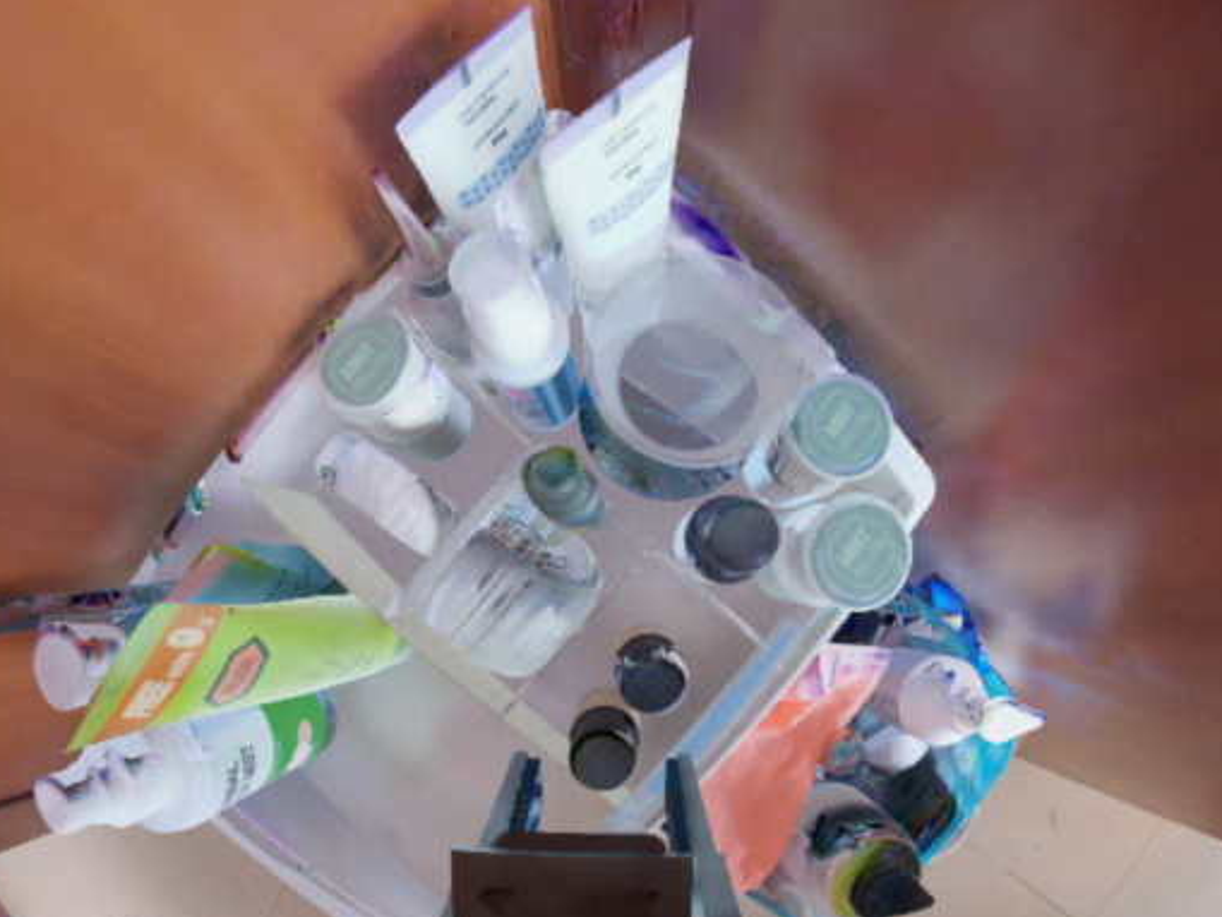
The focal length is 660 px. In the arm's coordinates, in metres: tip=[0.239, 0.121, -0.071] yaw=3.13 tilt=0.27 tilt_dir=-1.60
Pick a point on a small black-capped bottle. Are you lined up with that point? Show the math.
Small black-capped bottle: pixel (598, 740)
Spot straight below the gripper: (603, 767)
Offset right in the picture: about -0.001 m
Offset up in the picture: about 0.009 m
Picture right, in the arm's axes = (cos(yaw), sin(yaw)) = (cos(3.13), sin(3.13)) = (-1.000, 0.012)
Picture up, in the arm's axes = (-sin(yaw), cos(yaw)) = (-0.012, -1.000)
Move = offset right * picture right + offset up * picture up = -0.001 * (-1.000, 0.012) + 0.009 * (-0.012, -1.000) = (0.001, -0.009) m
Target = tip + move = (0.239, 0.121) + (0.001, -0.009) = (0.240, 0.112) m
Length of the move = sqrt(0.001^2 + (-0.009)^2) = 0.009 m
Lined up (within 0.02 m)? 0.009 < 0.02, so yes
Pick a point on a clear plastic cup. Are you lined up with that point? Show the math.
Clear plastic cup: pixel (656, 351)
Spot straight below the gripper: (603, 767)
Offset right in the picture: about 0.015 m
Offset up in the picture: about 0.116 m
Picture right, in the arm's axes = (cos(yaw), sin(yaw)) = (cos(3.13), sin(3.13)) = (-1.000, 0.012)
Picture up, in the arm's axes = (-sin(yaw), cos(yaw)) = (-0.012, -1.000)
Move = offset right * picture right + offset up * picture up = 0.015 * (-1.000, 0.012) + 0.116 * (-0.012, -1.000) = (-0.016, -0.116) m
Target = tip + move = (0.239, 0.121) + (-0.016, -0.116) = (0.223, 0.005) m
Length of the move = sqrt((-0.016)^2 + (-0.116)^2) = 0.117 m
Lined up (within 0.02 m)? 0.117 >= 0.02, so no
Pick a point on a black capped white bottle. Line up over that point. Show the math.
Black capped white bottle: pixel (719, 538)
Spot straight below the gripper: (603, 767)
Offset right in the picture: about 0.031 m
Offset up in the picture: about 0.067 m
Picture right, in the arm's axes = (cos(yaw), sin(yaw)) = (cos(3.13), sin(3.13)) = (-1.000, 0.012)
Picture up, in the arm's axes = (-sin(yaw), cos(yaw)) = (-0.012, -1.000)
Move = offset right * picture right + offset up * picture up = 0.031 * (-1.000, 0.012) + 0.067 * (-0.012, -1.000) = (-0.032, -0.067) m
Target = tip + move = (0.239, 0.121) + (-0.032, -0.067) = (0.207, 0.054) m
Length of the move = sqrt((-0.032)^2 + (-0.067)^2) = 0.074 m
Lined up already (within 0.02 m)? 0.074 >= 0.02, so no
